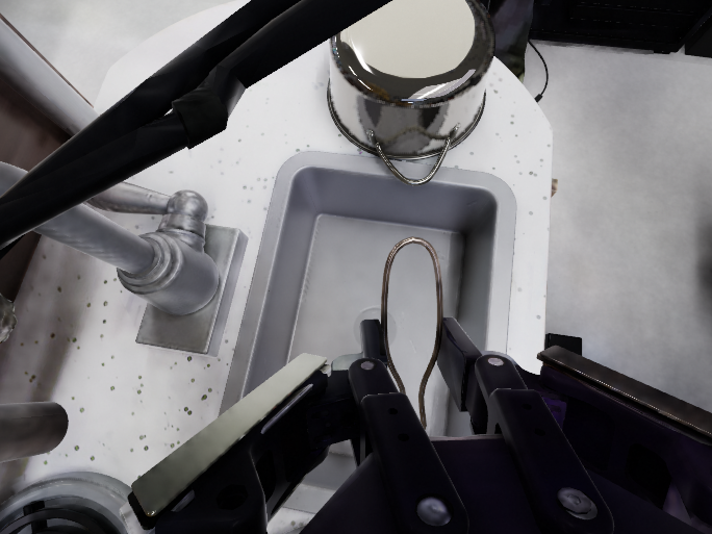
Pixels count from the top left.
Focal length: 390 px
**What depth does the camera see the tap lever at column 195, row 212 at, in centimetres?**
25.6

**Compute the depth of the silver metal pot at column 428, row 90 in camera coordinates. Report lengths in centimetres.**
25.9

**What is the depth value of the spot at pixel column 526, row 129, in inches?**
12.5

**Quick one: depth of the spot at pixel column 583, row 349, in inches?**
31.9

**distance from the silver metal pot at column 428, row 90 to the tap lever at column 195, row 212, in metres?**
0.171

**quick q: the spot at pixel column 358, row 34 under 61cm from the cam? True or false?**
True.

